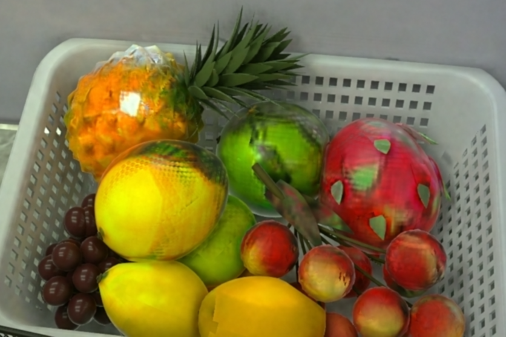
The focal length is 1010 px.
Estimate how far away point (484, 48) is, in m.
0.732
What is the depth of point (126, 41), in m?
0.780
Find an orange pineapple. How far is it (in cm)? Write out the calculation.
Pixel: (106, 107)
Opposite edges: (66, 133), (287, 45)
Apparent size = √((287 − 66)² + (133 − 45)²) = 238 px
True size ≈ 17.3 cm
Depth = focal length × true size ÷ apparent size = 1010 × 17.3 ÷ 238 = 73.4 cm
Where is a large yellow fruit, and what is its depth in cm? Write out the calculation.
Pixel: (175, 180)
Opposite edges: (95, 200), (227, 200)
Apparent size = 227 − 95 = 132 px
True size ≈ 9.0 cm
Depth = focal length × true size ÷ apparent size = 1010 × 9.0 ÷ 132 = 68.9 cm
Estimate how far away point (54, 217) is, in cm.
74.3
